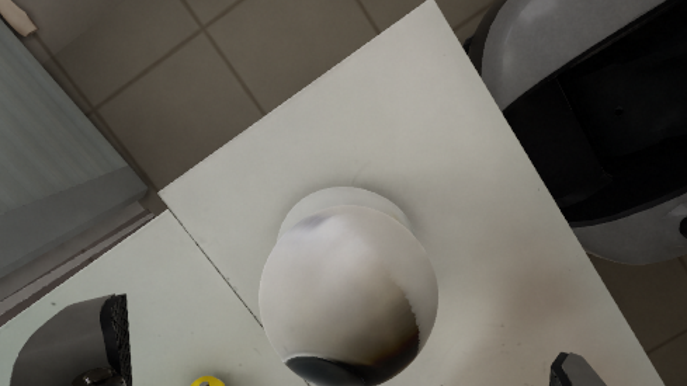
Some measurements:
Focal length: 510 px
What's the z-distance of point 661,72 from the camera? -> about 89.6 centimeters
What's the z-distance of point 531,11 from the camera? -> about 84.4 centimeters
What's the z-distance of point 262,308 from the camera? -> about 21.4 centimeters
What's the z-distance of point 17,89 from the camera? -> about 107.6 centimeters
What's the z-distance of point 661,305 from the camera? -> about 132.0 centimeters
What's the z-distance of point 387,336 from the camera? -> about 19.3 centimeters
